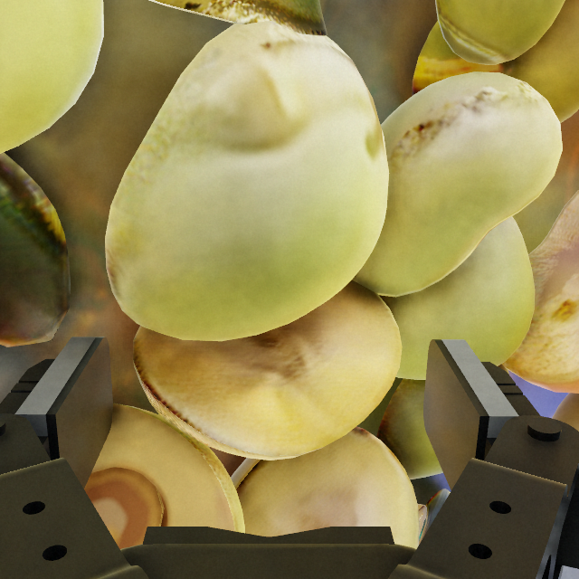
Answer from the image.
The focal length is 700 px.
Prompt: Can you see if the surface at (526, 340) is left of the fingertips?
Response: No

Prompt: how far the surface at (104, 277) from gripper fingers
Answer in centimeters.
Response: 4.7 cm

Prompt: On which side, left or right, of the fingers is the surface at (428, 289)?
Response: Right

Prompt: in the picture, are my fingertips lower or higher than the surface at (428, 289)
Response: Lower

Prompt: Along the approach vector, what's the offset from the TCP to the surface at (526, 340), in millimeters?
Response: 44 mm

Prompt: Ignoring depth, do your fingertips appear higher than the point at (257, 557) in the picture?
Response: Yes

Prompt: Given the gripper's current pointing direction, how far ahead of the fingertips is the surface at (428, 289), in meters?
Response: 0.022 m

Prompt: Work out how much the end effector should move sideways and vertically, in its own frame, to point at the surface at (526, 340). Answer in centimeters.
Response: Right by 7.4 cm, then down by 1.0 cm

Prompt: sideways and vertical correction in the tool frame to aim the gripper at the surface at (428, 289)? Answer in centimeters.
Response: Right by 3.9 cm, then up by 1.3 cm

